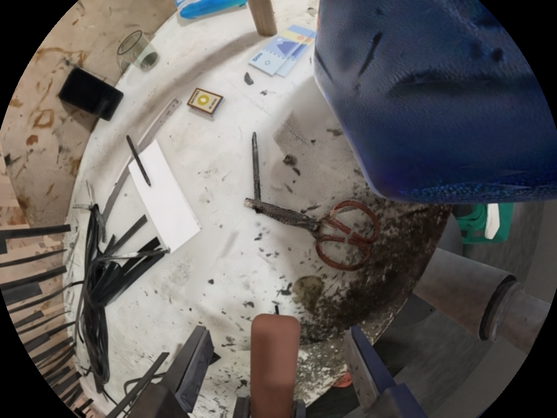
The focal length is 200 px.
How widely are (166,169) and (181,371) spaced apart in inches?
12.07

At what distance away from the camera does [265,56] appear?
270 millimetres

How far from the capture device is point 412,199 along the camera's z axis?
16.7 cm

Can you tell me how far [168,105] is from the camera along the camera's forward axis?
0.29 metres

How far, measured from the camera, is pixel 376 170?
7.61 inches

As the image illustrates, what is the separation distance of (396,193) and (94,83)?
564 mm

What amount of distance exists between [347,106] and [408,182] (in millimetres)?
106

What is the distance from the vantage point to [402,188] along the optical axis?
0.533ft

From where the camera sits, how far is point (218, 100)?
0.27 meters

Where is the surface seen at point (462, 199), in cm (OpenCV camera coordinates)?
(13.0, -0.7, 9.8)

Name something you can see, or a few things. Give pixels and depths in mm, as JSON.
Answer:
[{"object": "white paper slip", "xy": [165, 210], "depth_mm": 289}, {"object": "reddish-brown rounded bar", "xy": [282, 349], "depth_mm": 76}, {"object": "black phone", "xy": [89, 87], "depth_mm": 222}, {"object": "scissors", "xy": [294, 217], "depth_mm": 267}, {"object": "blue banknotes", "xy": [290, 38], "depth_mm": 266}]

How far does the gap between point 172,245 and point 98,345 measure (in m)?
0.47

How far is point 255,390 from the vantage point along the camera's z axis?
0.07 metres

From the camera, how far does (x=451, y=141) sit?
3.11 inches

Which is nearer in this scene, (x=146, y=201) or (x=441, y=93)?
(x=441, y=93)

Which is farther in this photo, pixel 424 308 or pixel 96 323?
pixel 424 308

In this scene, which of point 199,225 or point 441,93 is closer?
point 441,93

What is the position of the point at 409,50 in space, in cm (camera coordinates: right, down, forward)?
(7.5, -9.1, 7.0)
